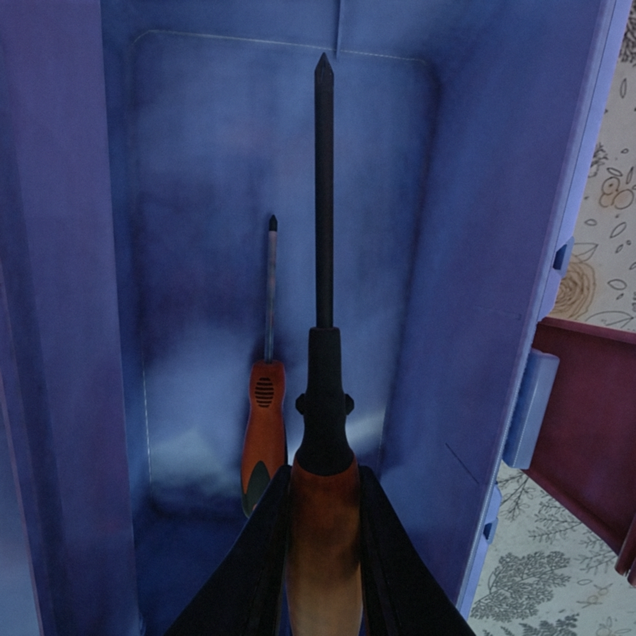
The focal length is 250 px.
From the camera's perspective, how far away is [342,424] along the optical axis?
7.6cm

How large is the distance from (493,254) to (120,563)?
127 mm

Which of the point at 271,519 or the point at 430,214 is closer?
the point at 271,519

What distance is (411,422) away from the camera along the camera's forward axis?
0.113 metres

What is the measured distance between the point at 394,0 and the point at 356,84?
2.6 centimetres

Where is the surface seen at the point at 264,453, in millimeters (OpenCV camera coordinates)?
(-26, 65, 119)

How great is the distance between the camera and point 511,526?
0.158 metres

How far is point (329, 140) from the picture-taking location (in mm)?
69

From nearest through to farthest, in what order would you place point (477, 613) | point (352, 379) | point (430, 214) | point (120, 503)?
point (120, 503)
point (430, 214)
point (352, 379)
point (477, 613)

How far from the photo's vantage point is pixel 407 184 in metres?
0.117

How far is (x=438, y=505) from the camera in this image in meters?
0.088

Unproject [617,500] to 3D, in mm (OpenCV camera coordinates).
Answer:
(69, 42, 58)

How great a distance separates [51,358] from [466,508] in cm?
10.6

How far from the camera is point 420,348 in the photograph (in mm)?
110

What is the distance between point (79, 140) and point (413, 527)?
15.5cm

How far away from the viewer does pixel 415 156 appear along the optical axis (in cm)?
11.5

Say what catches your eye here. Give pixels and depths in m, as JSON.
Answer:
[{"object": "screwdriver", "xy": [308, 568], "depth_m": 0.074}]

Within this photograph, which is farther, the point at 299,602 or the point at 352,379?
the point at 352,379
